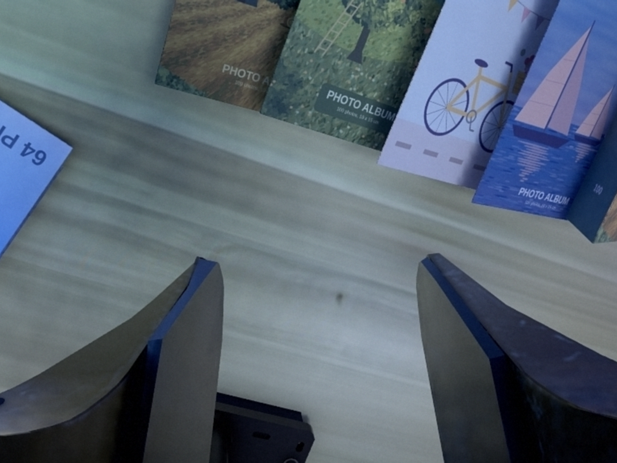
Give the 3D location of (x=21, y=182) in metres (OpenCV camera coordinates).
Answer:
(-0.193, -0.033, 0.428)

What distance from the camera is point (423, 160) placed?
40.6 cm

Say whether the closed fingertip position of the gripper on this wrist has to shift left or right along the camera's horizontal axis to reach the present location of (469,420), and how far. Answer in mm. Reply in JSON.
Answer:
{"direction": "right", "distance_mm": 25}

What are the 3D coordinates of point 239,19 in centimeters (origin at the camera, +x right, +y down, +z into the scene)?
(-4.2, -13.0, 39.4)

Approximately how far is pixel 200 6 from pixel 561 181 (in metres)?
0.263

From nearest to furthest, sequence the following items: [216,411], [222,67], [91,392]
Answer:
[91,392] < [222,67] < [216,411]

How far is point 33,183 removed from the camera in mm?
430

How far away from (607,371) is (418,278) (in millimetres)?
70

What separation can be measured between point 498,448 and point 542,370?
0.014 meters

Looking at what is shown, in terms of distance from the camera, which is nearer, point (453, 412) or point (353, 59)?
point (453, 412)

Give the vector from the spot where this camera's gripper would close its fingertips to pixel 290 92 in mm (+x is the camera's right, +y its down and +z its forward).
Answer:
(-12, -89, 241)

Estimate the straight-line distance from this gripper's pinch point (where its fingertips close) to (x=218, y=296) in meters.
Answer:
0.024

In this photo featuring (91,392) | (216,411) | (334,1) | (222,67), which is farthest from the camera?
(216,411)

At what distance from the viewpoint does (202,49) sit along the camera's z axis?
0.393m

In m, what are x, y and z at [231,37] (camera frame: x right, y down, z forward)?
(-0.048, -0.120, 0.396)

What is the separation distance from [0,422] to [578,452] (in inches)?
2.39

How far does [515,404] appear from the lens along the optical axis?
3.39 inches

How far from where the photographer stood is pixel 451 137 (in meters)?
0.410

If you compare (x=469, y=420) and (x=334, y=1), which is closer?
(x=469, y=420)

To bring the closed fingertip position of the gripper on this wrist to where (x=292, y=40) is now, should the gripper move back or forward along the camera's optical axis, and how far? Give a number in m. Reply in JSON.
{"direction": "forward", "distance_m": 0.228}

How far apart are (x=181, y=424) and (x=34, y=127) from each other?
1.211ft

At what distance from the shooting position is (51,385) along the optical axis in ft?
0.274

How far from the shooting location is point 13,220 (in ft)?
1.415

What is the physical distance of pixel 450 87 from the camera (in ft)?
1.278

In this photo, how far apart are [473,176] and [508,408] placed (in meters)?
0.367

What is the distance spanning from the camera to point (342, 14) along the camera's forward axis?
37.8 cm

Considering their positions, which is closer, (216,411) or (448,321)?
(448,321)
